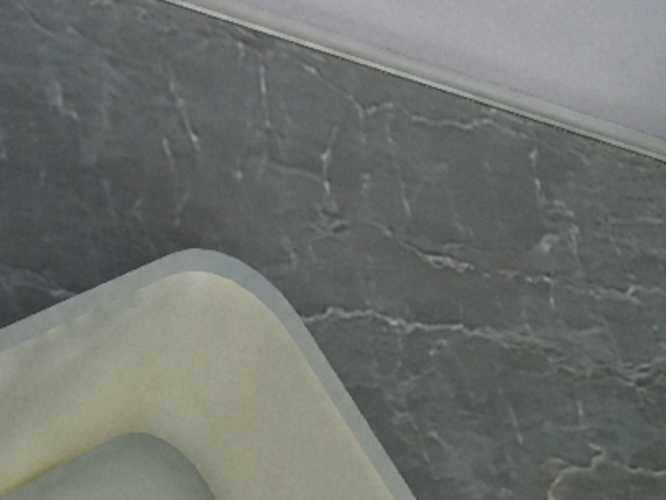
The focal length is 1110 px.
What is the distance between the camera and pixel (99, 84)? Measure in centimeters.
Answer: It's about 34.7 cm away.
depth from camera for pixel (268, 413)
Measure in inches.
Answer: It's about 10.0 in away.
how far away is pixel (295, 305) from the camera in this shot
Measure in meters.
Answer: About 0.328 m from the camera.
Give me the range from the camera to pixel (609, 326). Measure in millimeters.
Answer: Estimated at 363 mm.
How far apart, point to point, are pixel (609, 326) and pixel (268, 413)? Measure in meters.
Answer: roughly 0.151 m
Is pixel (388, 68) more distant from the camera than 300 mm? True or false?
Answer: true
